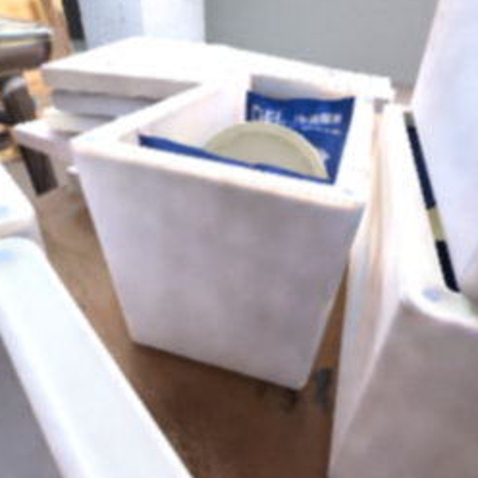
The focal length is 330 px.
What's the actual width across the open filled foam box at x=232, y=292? 13.9cm
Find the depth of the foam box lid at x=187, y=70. 33.0cm
